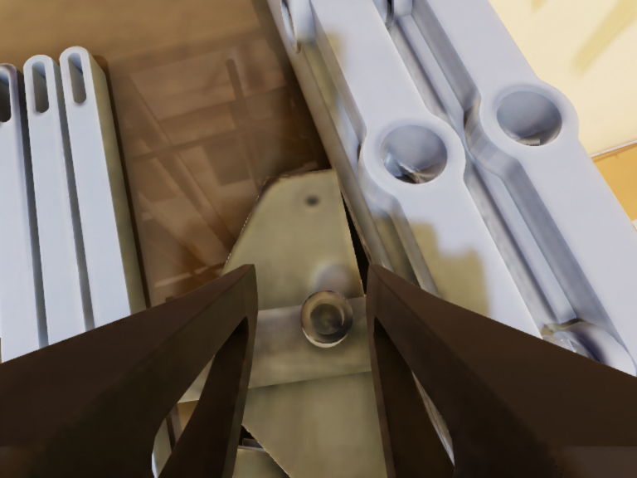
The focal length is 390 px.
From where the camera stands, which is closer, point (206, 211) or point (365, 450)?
point (365, 450)

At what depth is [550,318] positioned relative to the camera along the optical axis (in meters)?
0.128

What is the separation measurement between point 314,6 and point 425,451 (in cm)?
15.0

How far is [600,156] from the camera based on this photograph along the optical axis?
1046 mm

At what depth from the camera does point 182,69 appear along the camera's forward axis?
0.195 metres

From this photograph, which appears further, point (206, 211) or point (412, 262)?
point (206, 211)

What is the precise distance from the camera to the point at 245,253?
5.46 inches

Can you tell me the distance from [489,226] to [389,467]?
0.319 ft

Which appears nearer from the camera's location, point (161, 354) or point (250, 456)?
point (161, 354)

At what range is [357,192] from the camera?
0.145 metres

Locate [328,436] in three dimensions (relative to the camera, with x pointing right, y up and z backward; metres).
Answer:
(0.003, -0.061, -0.120)

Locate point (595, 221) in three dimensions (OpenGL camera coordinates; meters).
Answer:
(0.086, 0.005, -0.121)

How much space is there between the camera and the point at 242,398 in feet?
0.289

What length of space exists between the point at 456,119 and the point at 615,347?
90mm

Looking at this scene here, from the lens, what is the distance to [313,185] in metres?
0.147

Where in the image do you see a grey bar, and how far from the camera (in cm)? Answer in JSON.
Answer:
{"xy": [96, 161], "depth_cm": 16.1}

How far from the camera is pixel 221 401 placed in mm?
82

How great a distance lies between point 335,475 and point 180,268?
0.097 metres
